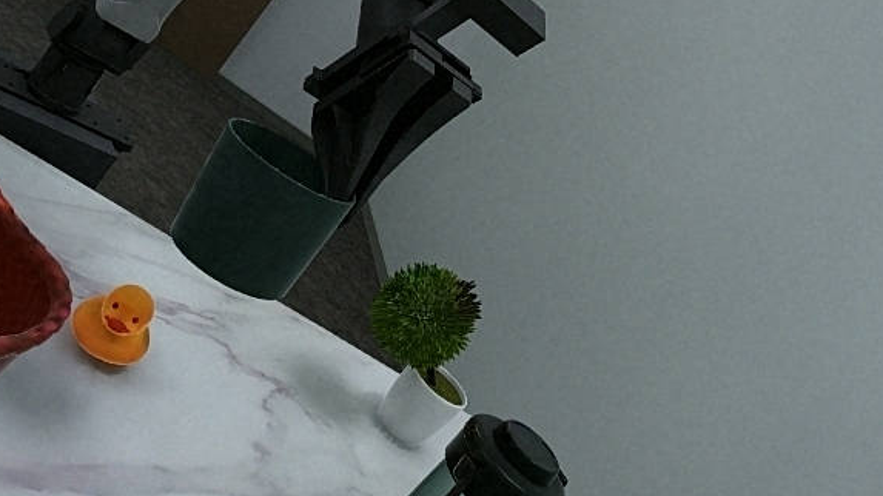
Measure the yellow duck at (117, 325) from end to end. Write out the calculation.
True size ≈ 6.0 cm
Edges: (70, 325), (149, 325)
Size in the image = 149 - 70 = 79 px
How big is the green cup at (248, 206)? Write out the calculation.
True size ≈ 8.8 cm
Edges: (198, 174), (317, 252)
Size in the image = √((317 - 198)² + (252 - 174)²) = 142 px
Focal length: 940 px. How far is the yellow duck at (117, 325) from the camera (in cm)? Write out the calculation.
Depth = focal length × true size / size in the image = 940 × 6.0 / 79 = 71.4 cm
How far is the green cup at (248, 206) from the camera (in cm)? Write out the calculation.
Depth = focal length × true size / size in the image = 940 × 8.8 / 142 = 58.3 cm
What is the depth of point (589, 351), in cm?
244.3
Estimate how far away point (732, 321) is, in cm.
210.2
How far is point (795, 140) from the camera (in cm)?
225.7
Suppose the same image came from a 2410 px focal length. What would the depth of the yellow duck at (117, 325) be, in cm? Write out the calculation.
Depth = focal length × true size / size in the image = 2410 × 6.0 / 79 = 183.0 cm
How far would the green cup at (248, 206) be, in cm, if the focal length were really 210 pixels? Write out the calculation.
Depth = focal length × true size / size in the image = 210 × 8.8 / 142 = 13.0 cm
